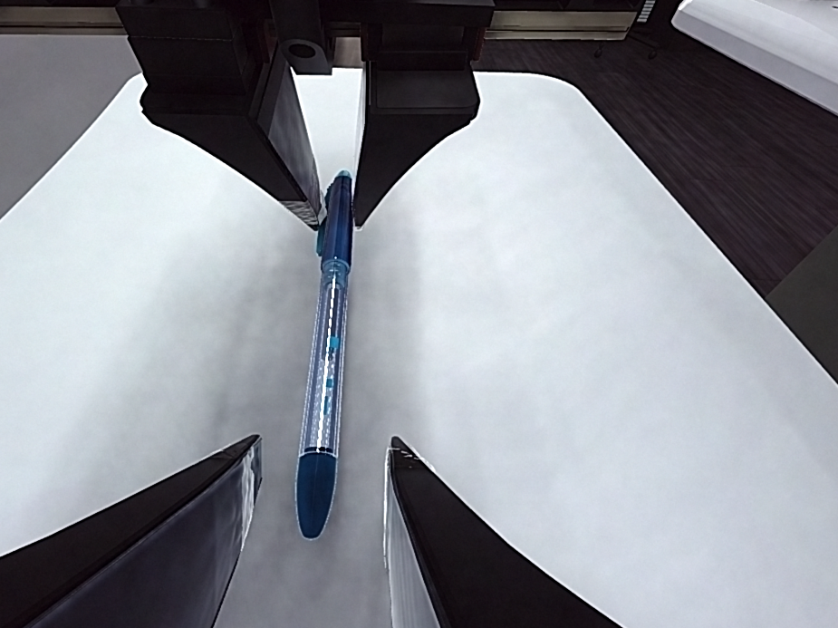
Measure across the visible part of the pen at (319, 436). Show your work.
Real span ≈ 8.6 cm
Edges: (310, 539), (336, 259)
Apparent span = √((336 - 310)² + (539 - 259)²) = 281 px
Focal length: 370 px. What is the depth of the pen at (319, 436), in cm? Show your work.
Distance = focal length × real span / apparent span = 370 × 8.6 / 281 = 11.3 cm
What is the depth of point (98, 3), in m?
0.096
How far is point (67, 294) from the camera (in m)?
0.189
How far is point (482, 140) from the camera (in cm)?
30.7
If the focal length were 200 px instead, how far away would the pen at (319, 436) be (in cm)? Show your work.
Distance = focal length × real span / apparent span = 200 × 8.6 / 281 = 6.1 cm
